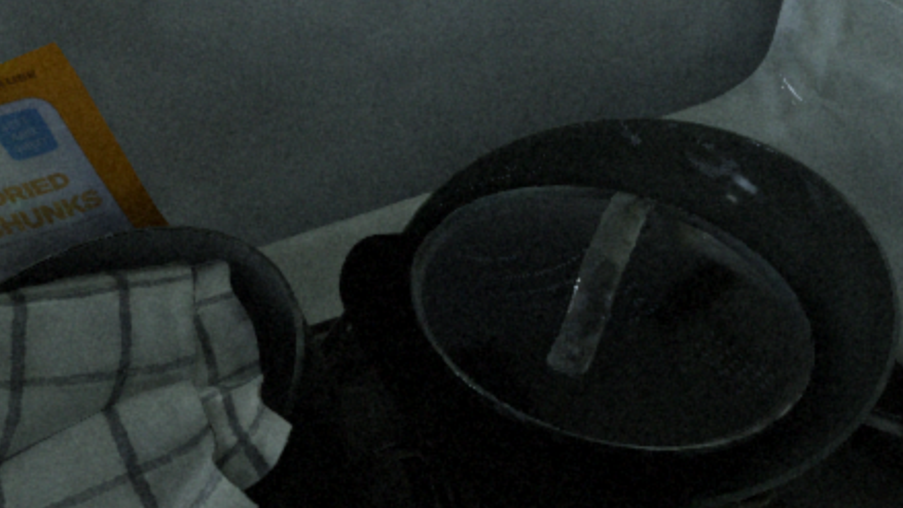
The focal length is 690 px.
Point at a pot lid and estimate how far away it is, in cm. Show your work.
Location: (667, 307)
Edge pixels: (409, 271), (812, 372)
Apparent span = √((812 − 409)² + (372 − 271)²) = 415 px
Real span ≈ 16.6 cm
Depth = focal length × real span / apparent span = 690 × 16.6 / 415 = 27.6 cm
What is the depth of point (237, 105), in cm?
40.6
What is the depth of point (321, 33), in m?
0.389
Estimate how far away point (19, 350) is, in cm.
26.6
